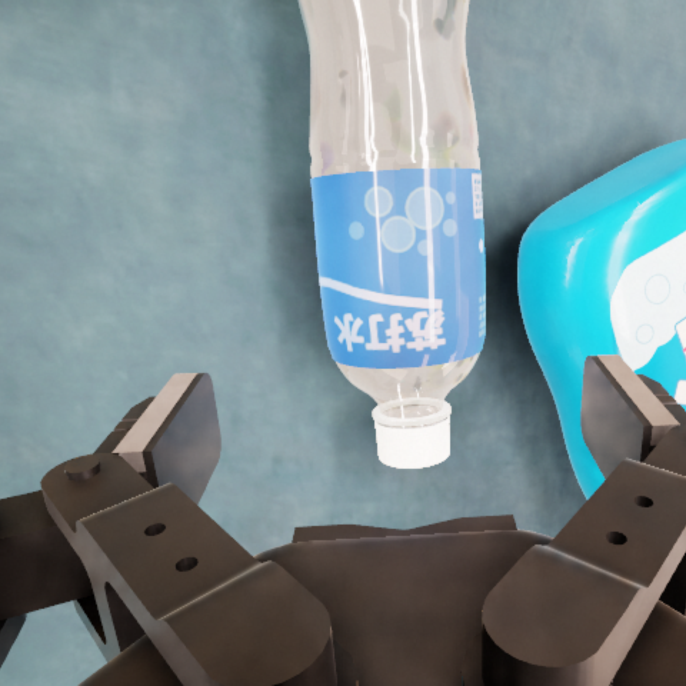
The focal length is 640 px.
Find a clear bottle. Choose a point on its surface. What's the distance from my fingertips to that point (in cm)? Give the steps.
Where the fingertips would meet: at (401, 390), depth ≈ 15.6 cm
Clear bottle: at (378, 135), depth ≈ 21.0 cm
Ahead = object depth − fingertip depth = 21.0 − 15.6 = 5.4 cm
Right of the fingertips ≈ -1.1 cm
Down from the fingertips ≈ -7.9 cm
Straight-line distance = √(ahead² + right² + down²) = √(5.4² + (-1.1)² + (-7.9)²) = 9.6 cm
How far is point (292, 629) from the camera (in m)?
0.061
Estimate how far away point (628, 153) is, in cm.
32.7
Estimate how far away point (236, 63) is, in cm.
24.3
